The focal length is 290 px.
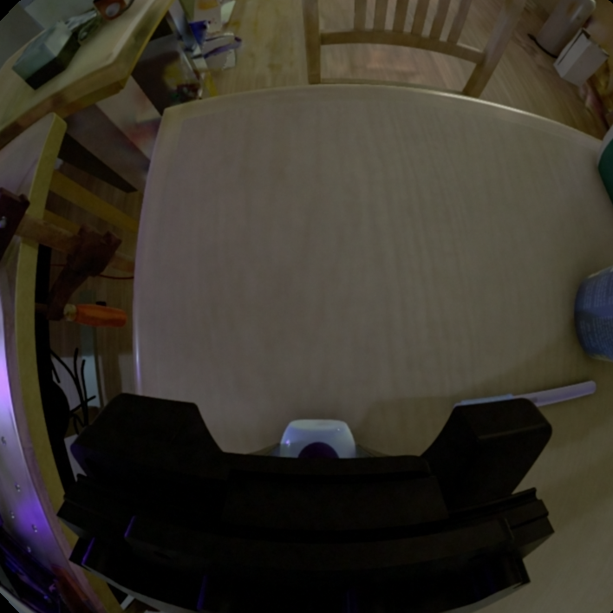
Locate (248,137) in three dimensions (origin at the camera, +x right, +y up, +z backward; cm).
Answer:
(-4.4, 12.6, -19.1)

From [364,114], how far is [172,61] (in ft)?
3.627

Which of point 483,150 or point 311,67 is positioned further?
point 311,67

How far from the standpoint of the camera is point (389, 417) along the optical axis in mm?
168

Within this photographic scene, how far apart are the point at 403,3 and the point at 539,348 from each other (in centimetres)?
70.1

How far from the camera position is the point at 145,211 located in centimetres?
19.1

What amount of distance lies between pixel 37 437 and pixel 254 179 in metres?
0.262

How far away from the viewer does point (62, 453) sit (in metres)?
0.238

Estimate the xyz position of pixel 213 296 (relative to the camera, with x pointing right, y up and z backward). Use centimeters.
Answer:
(-5.9, 0.6, -18.1)

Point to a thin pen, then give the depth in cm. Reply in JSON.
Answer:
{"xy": [542, 400], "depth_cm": 15.1}

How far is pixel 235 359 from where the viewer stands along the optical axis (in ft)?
0.580

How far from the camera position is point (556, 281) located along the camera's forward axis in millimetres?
167

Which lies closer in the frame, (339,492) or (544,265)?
(339,492)

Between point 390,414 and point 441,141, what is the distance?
0.200 meters

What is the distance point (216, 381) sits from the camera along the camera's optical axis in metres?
0.176

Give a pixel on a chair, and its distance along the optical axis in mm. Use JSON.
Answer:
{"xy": [494, 45], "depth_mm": 377}

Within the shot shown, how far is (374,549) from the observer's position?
0.024 metres

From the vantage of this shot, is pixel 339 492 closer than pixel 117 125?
Yes

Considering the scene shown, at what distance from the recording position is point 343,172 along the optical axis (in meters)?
0.184
